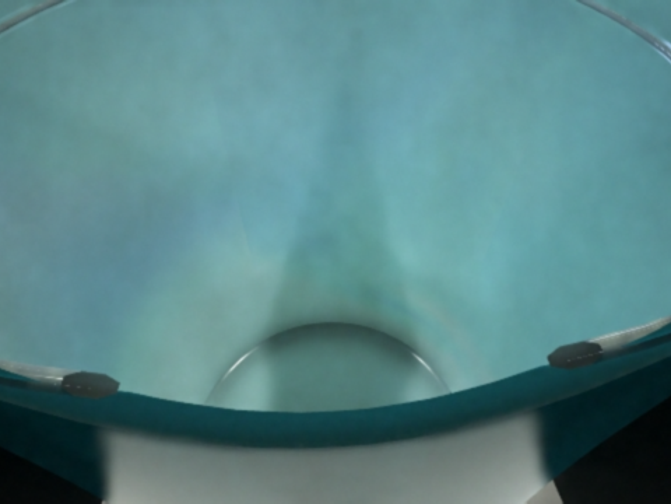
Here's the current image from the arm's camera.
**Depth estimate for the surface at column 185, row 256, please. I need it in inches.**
4.0 inches.

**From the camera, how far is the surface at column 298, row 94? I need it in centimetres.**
9.5 centimetres.

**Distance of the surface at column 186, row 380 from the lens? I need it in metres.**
0.113 metres.

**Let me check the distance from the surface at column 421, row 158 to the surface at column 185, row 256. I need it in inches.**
1.9 inches.

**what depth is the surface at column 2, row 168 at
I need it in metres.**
0.064 metres.

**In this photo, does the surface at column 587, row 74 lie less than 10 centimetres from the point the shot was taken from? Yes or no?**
Yes.

